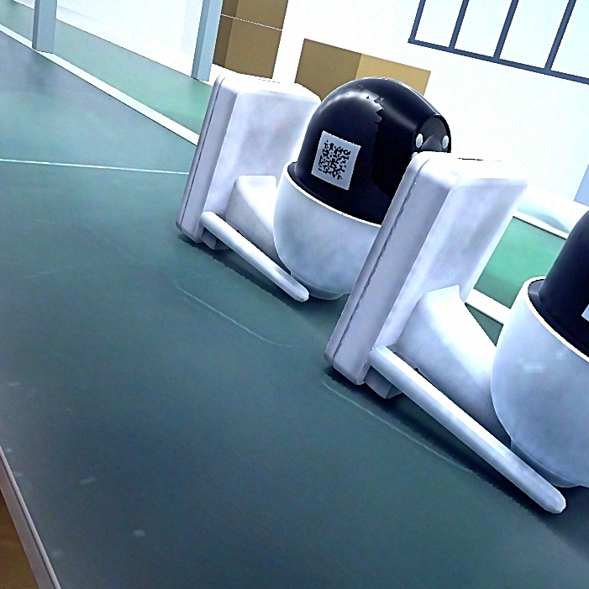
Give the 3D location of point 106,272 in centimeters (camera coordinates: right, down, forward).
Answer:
(-13.6, -1.6, 44.8)

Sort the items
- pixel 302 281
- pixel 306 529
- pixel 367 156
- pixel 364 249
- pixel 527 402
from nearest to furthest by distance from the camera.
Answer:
pixel 306 529 → pixel 527 402 → pixel 367 156 → pixel 364 249 → pixel 302 281

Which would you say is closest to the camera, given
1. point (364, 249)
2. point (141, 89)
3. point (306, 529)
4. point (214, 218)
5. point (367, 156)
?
point (306, 529)

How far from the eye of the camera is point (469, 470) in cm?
32.8

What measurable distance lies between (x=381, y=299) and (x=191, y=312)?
13.9 cm

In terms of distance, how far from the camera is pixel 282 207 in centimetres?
45.4

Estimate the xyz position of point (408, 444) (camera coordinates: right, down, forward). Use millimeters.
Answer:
(62, 82, 338)

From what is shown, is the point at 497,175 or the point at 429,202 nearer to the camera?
the point at 429,202

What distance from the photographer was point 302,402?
35.1cm

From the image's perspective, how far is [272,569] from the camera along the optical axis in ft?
0.784

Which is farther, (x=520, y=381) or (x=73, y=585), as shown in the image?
(x=520, y=381)

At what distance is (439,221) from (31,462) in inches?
8.85

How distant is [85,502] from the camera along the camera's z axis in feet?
0.814

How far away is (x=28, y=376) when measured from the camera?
315 mm

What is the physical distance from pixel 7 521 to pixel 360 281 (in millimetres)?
1076

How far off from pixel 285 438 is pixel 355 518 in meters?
0.059

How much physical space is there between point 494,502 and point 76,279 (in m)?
0.299

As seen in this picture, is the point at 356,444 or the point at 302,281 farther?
the point at 302,281

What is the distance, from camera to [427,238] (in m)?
0.327

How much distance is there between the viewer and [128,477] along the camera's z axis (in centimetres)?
26.6

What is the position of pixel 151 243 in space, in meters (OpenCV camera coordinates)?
(-0.120, -0.043, 0.522)

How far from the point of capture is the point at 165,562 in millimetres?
231

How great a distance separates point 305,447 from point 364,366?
0.074 m
